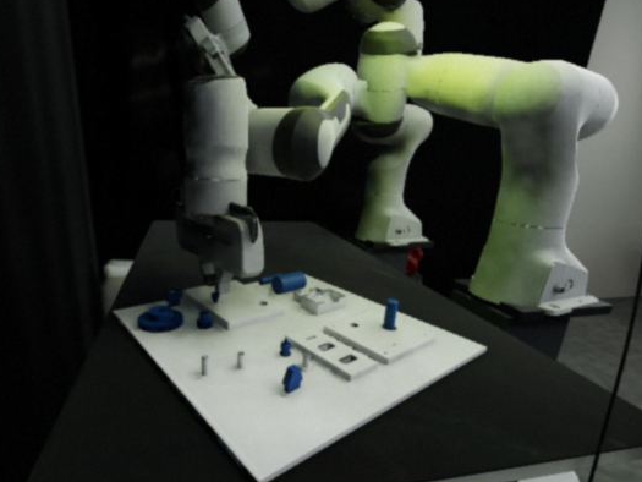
The scene depth at the white task board @ (x=232, y=387) is 375 mm.
The distance from the camera to the large blue gear @ (x=155, y=319) is 482 mm.
The nearer to the camera, of point (x=479, y=104) and point (x=358, y=252), is point (x=479, y=104).
Measured from the camera, point (x=417, y=430) is 356 mm away.
In this image, the depth of point (x=433, y=330) is roughly 570 mm.
